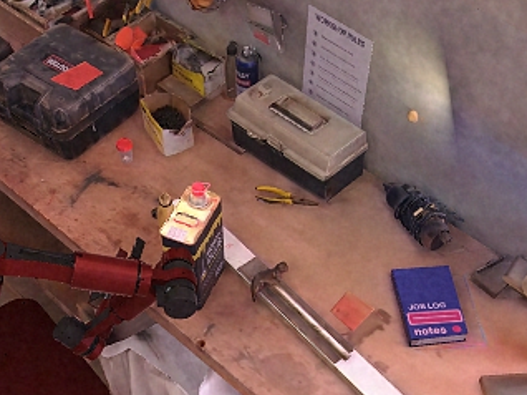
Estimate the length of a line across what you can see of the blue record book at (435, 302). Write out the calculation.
Real size ≈ 14.8 cm
Opposite edges: (399, 312), (457, 297)
Size in pixels = sqrt((457 - 399)^2 + (312 - 297)^2) = 60 px
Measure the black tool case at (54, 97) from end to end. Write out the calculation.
Real size ≈ 37.4 cm
Opposite edges: (13, 128), (117, 50)
Size in pixels = sqrt((117 - 13)^2 + (128 - 50)^2) = 130 px
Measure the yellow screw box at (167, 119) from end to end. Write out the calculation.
Real size ≈ 19.1 cm
Opposite edges: (158, 91), (178, 152)
Size in pixels = sqrt((178 - 158)^2 + (152 - 91)^2) = 64 px
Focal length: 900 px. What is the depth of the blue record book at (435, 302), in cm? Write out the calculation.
Depth = focal length * real size / size in pixels = 900 * 14.8 / 60 = 222.0 cm
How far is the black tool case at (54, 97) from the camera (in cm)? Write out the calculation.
Depth = focal length * real size / size in pixels = 900 * 37.4 / 130 = 258.9 cm
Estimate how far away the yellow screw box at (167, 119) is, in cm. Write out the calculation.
Depth = focal length * real size / size in pixels = 900 * 19.1 / 64 = 268.6 cm
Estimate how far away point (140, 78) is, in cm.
263.6
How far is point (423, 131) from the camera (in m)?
2.202
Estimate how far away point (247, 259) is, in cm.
225.1
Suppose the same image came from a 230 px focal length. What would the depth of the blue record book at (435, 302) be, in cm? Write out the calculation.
Depth = focal length * real size / size in pixels = 230 * 14.8 / 60 = 56.7 cm
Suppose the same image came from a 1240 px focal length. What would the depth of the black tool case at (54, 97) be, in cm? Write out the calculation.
Depth = focal length * real size / size in pixels = 1240 * 37.4 / 130 = 356.7 cm
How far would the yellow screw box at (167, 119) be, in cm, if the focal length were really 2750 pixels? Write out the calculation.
Depth = focal length * real size / size in pixels = 2750 * 19.1 / 64 = 820.7 cm
